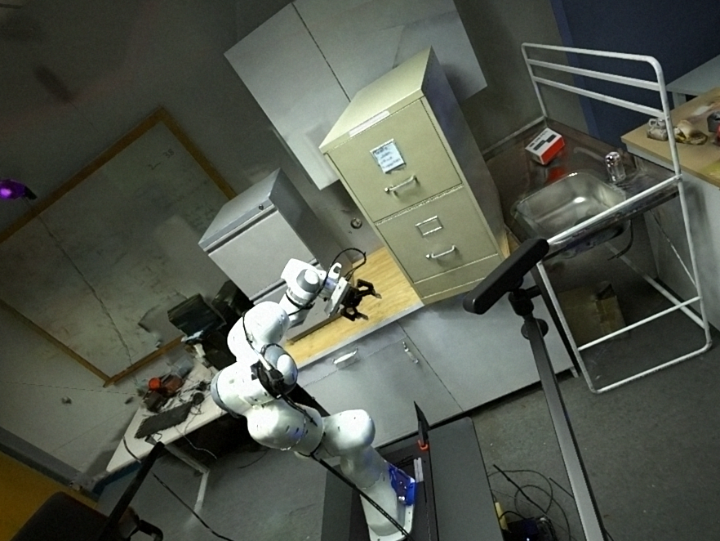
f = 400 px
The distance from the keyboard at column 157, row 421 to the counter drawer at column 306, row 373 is 4.3 feet.
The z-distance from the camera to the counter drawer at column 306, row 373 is 6.4 feet.
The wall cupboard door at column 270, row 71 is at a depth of 6.1 feet.
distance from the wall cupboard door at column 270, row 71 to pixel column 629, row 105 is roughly 4.9 feet
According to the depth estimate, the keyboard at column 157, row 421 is 8.5 feet from the camera.
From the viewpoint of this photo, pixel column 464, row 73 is 6.3 feet away.
